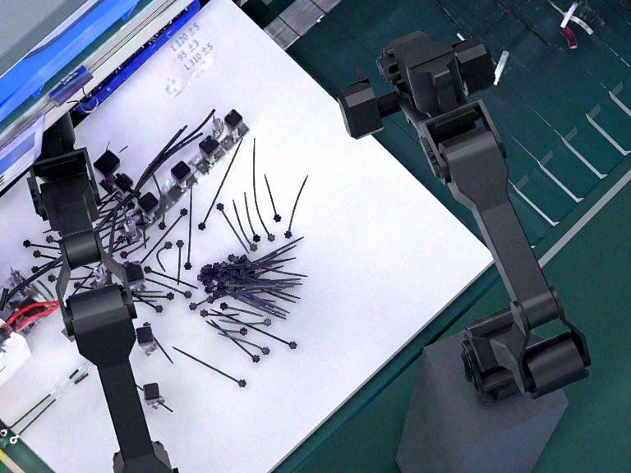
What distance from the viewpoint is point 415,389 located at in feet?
10.678

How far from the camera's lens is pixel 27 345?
2972 mm

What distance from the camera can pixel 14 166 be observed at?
2.811 meters

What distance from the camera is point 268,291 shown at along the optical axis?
304.1 cm

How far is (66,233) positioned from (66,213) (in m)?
0.068

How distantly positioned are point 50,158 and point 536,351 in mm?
675

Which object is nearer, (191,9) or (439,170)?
(439,170)

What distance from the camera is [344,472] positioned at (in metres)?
3.766

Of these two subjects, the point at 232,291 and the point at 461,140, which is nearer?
the point at 461,140

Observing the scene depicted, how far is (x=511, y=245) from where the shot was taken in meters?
2.615

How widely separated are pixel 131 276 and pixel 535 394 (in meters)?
0.598

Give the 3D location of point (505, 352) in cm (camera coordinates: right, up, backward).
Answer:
(22.4, -13.7, -279.4)

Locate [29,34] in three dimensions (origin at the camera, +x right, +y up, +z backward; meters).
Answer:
(-0.224, 0.158, -1.852)

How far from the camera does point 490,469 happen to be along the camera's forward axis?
3278mm

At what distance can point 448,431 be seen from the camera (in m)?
3.122

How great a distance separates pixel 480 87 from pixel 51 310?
617 mm
